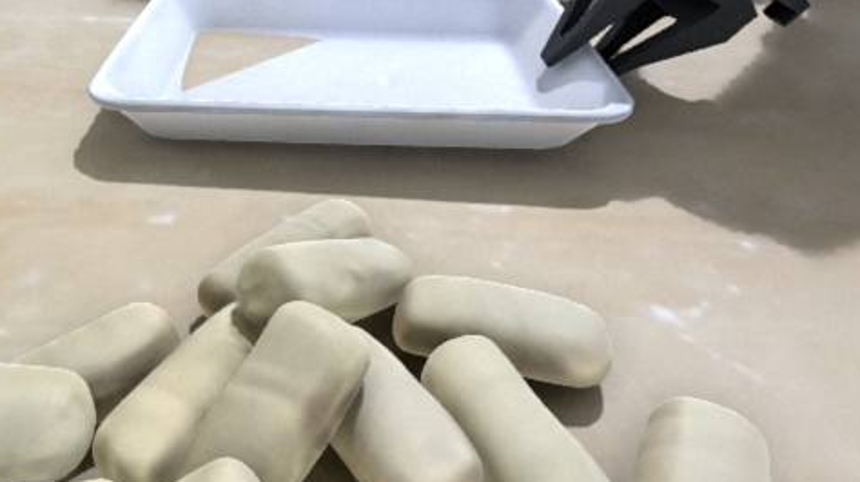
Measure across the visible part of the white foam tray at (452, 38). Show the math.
Actual size: about 24.4 cm
Edges: (108, 55), (613, 71)
Size in pixels = sqrt((613 - 108)^2 + (71 - 55)^2) = 505 px
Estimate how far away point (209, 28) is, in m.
0.401
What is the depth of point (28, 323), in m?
0.208
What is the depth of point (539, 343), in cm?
19.1
